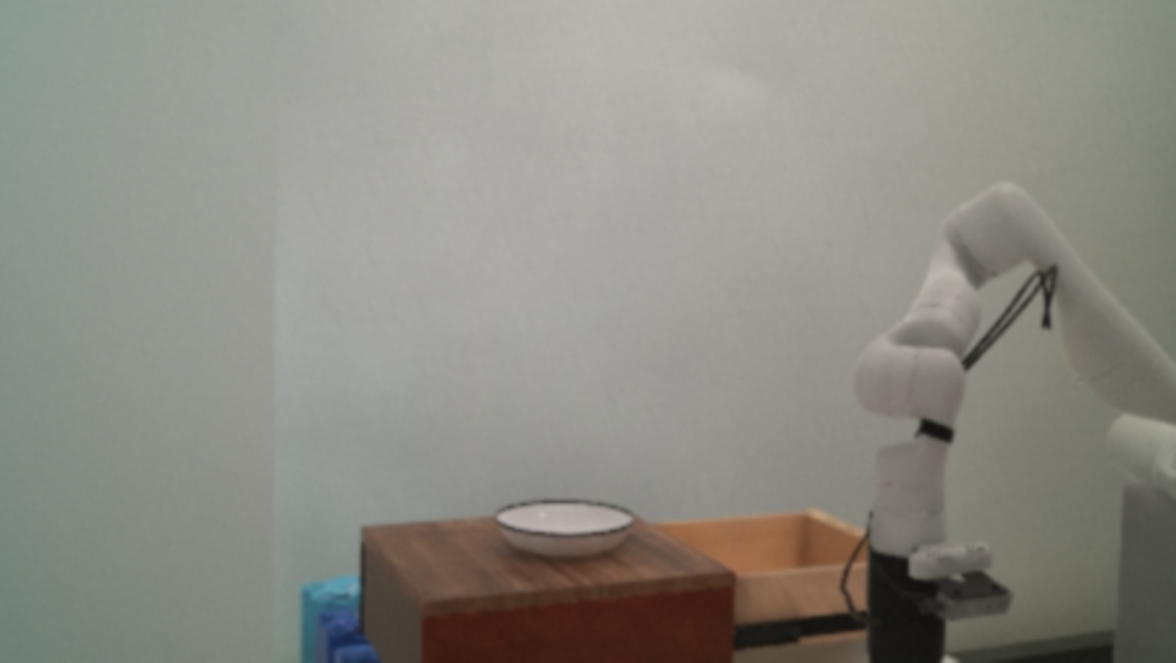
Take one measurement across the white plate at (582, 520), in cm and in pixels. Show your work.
True size: about 16.0 cm
Edges: (500, 528), (631, 528)
Size in the image = 631 - 500 = 131 px
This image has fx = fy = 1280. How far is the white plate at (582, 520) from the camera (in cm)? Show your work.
Distance from the camera = focal length * true size / size in the image = 1280 * 16.0 / 131 = 156.3 cm
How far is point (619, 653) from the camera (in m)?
1.471
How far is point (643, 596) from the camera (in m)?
1.478
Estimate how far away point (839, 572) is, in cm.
161.1
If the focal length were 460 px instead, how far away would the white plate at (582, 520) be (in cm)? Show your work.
Distance from the camera = focal length * true size / size in the image = 460 * 16.0 / 131 = 56.2 cm
